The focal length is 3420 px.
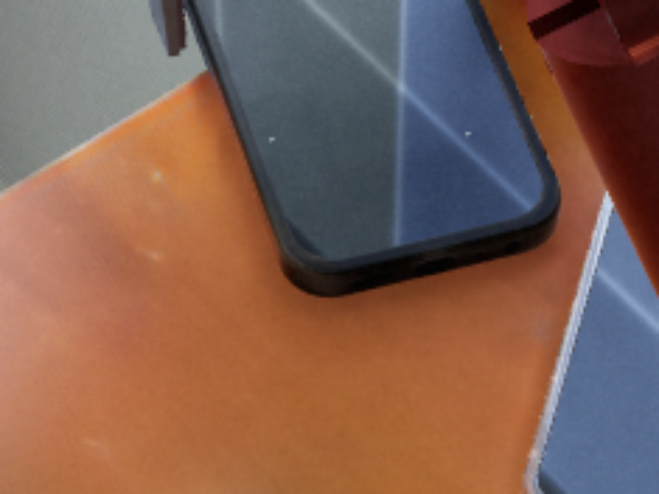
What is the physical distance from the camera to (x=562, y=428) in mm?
928

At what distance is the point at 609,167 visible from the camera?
0.647 meters

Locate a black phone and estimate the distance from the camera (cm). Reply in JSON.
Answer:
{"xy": [351, 172], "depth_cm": 98.1}

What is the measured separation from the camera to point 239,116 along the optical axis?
993mm

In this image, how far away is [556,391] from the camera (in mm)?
934

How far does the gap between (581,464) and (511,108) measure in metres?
0.125

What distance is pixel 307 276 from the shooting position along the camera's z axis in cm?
96.1

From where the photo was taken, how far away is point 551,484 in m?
0.917

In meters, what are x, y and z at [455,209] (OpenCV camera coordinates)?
(0.036, -0.011, 0.973)

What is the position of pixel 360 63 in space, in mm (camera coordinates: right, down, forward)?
(9, -54, 1006)

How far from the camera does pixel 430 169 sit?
3.221 feet

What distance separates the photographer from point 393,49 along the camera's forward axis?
1.009 meters
